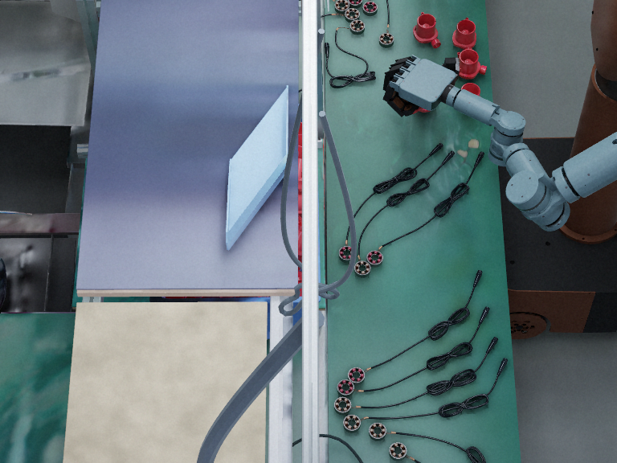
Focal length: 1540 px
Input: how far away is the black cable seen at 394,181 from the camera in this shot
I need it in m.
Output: about 3.46 meters
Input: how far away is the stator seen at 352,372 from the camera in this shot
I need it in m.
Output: about 3.22 meters
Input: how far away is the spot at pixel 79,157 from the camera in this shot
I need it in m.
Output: about 3.47 meters
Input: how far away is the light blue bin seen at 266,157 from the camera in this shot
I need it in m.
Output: about 2.88 meters
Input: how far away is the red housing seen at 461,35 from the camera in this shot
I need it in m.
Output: about 3.61 meters
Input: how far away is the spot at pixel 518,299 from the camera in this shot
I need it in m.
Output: about 3.89 meters
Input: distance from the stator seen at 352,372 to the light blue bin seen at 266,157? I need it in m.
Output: about 0.58 meters
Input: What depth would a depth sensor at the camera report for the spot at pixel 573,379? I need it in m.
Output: about 4.04 meters
